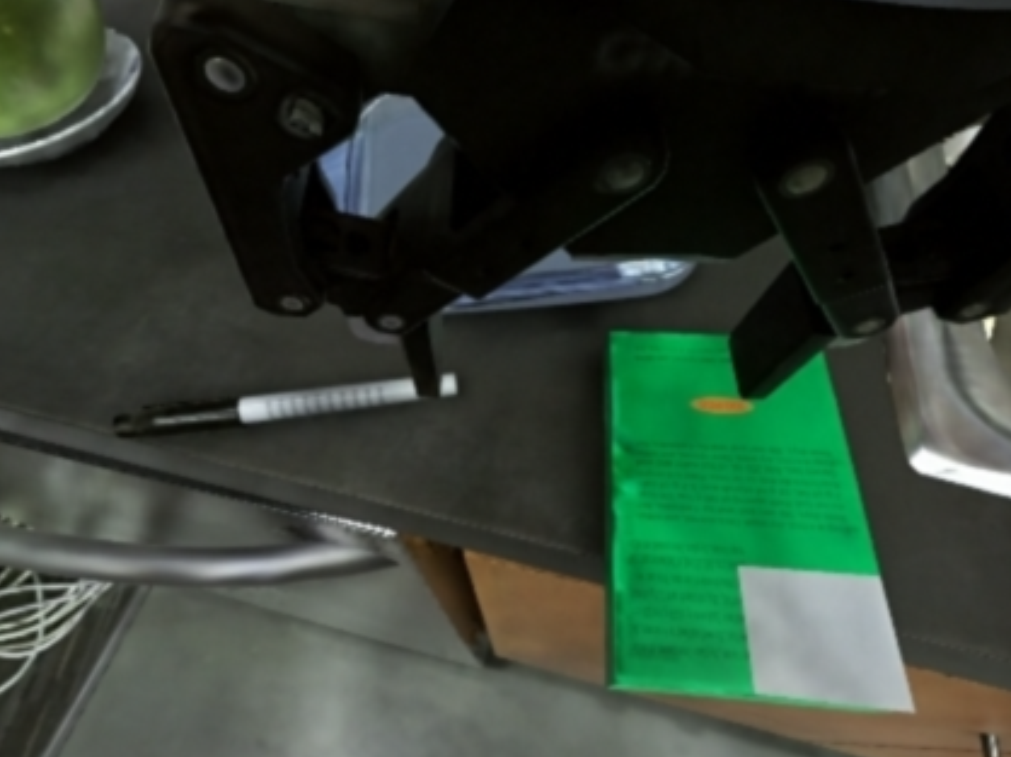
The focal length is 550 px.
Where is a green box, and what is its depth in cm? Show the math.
Position in the image: (685, 523)
Opposite edges: (605, 523), (865, 521)
Apparent size = √((865 - 605)² + (523 - 521)²) = 260 px
True size ≈ 8.4 cm
Distance = focal length · true size / apparent size = 550 · 8.4 / 260 = 17.8 cm
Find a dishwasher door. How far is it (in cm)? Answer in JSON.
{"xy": [83, 545], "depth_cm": 28.4}
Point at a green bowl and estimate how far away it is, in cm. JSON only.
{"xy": [20, 10], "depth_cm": 25.9}
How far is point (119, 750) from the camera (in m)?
0.903
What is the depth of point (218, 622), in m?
1.002
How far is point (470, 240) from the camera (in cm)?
8.8
